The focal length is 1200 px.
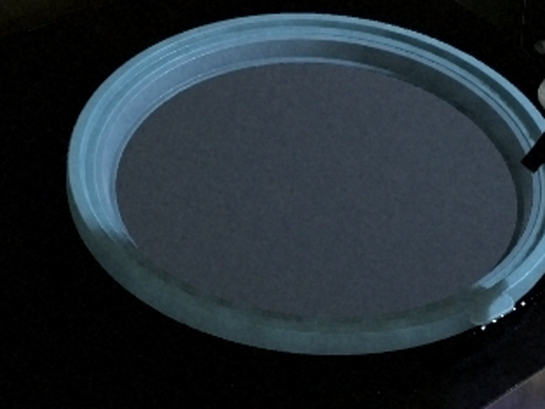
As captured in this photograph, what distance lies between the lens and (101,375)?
45.7cm

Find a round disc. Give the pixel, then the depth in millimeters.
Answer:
(171,188), 539 millimeters

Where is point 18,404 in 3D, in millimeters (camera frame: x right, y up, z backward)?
(-94, -74, -444)

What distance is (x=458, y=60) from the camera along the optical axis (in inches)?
23.52

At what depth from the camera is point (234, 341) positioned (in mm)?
472

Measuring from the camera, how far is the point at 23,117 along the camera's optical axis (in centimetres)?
57.6

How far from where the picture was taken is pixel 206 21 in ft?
2.117

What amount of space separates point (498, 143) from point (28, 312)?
23.7 cm

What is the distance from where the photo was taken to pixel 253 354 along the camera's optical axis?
0.468m

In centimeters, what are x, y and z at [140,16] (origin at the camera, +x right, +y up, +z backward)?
(-7.0, 10.0, -64.6)

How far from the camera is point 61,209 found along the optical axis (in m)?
0.527

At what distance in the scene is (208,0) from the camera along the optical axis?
0.661 metres
